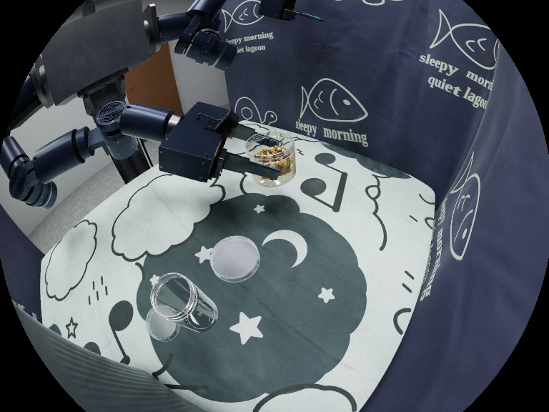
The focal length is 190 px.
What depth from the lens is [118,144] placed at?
259 millimetres

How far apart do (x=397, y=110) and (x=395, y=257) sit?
15.17 inches

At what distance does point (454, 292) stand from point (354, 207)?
27.5cm

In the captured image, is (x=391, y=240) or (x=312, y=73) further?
(x=312, y=73)

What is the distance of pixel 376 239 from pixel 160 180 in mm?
578

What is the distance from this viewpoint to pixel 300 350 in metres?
0.209

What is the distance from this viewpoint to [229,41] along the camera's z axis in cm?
53.9

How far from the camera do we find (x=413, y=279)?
0.260 m

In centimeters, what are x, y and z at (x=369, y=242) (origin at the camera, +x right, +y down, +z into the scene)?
(17.8, 6.9, 32.4)

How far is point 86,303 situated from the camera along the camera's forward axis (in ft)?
0.748

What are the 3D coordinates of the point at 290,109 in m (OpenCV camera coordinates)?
(0.056, -0.336, 0.609)

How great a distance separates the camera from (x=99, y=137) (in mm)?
233

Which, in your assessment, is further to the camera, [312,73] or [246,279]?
[312,73]

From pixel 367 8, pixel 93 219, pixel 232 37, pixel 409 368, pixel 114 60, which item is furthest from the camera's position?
pixel 232 37

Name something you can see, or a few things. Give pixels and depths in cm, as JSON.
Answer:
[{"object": "empty tall clear jar", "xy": [175, 290], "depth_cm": 22.5}, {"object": "clear plastic jar lid", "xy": [234, 251], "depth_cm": 31.2}]

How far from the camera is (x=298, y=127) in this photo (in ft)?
2.079

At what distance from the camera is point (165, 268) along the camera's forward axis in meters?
0.304

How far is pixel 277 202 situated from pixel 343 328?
27.8cm
